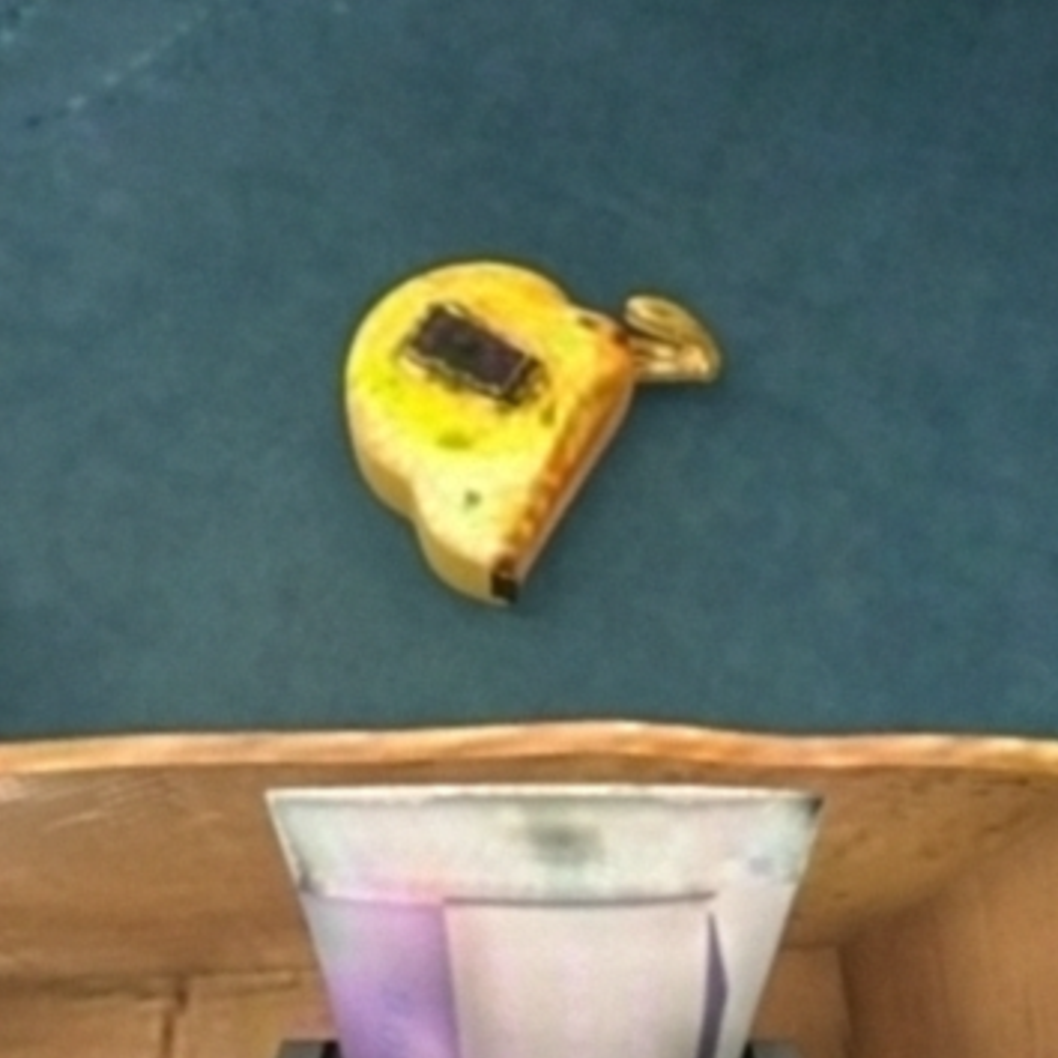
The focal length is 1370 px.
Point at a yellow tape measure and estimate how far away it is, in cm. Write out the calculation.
Pixel: (476, 348)
Edges: (391, 293), (591, 468)
Span in the image = √((591 - 391)² + (468 - 293)²) = 266 px
Physical span ≈ 6.6 cm
Distance = focal length × physical span / span in the image = 1370 × 6.6 / 266 = 34.0 cm
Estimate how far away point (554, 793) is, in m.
0.130
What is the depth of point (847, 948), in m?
0.311
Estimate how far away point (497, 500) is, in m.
0.327
